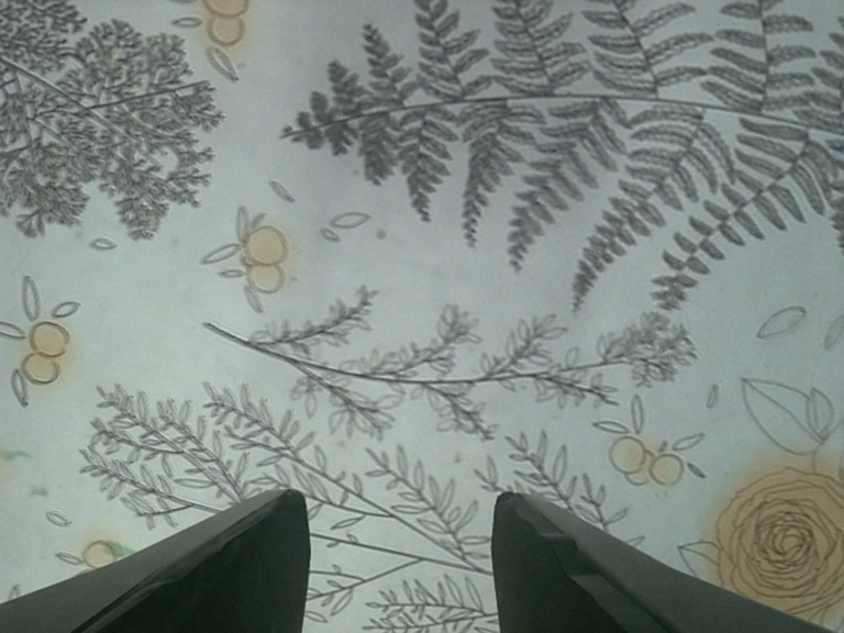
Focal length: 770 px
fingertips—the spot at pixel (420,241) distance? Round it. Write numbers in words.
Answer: ten centimetres
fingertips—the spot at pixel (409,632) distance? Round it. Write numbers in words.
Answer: thirteen centimetres
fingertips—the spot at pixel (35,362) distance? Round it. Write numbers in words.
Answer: fourteen centimetres
